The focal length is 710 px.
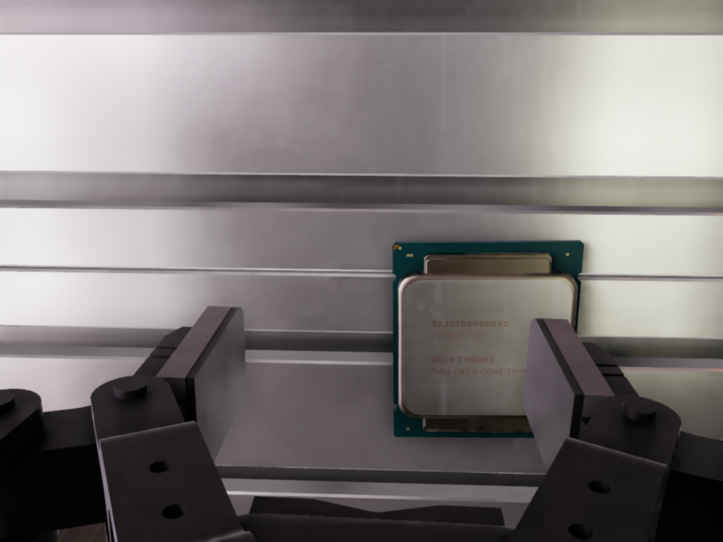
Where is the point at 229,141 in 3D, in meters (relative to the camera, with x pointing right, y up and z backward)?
(-0.031, 0.030, -0.165)

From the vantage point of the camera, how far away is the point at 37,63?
0.530 ft

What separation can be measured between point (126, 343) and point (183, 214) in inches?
1.86

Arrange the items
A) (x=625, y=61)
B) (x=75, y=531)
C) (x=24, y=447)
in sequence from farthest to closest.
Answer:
(x=75, y=531)
(x=625, y=61)
(x=24, y=447)

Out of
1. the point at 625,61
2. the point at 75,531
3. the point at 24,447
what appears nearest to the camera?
the point at 24,447

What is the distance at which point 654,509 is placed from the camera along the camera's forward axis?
3.10 inches

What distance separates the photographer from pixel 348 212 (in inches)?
6.65

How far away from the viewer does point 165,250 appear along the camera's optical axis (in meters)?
0.174

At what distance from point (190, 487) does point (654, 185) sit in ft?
0.463

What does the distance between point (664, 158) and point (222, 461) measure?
135 mm

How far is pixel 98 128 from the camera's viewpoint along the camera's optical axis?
0.543ft

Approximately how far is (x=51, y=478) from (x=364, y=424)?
9.4 cm

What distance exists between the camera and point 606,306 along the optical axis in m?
0.173

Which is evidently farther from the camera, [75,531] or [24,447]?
[75,531]

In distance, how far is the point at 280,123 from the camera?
6.43 inches

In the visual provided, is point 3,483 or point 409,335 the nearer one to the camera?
point 3,483

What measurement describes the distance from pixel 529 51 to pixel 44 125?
0.112 meters

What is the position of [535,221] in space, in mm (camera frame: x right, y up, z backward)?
(41, 12, -168)

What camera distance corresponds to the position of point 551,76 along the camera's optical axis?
0.157 m

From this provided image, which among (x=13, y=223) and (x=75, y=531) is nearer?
(x=13, y=223)

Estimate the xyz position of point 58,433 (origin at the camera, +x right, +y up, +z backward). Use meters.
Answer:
(-0.046, -0.025, -0.108)

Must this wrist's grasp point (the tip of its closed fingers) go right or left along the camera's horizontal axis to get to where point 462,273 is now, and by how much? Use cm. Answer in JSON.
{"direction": "right", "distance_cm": 1.9}

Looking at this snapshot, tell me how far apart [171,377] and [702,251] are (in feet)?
0.411

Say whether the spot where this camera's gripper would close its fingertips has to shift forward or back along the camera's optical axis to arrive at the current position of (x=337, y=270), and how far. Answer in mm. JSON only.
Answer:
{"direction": "forward", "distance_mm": 20}

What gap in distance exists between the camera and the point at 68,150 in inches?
6.59

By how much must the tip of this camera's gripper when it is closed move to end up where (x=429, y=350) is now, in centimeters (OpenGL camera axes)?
(1.2, -0.1, -1.9)

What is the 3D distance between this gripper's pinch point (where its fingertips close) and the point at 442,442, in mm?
46
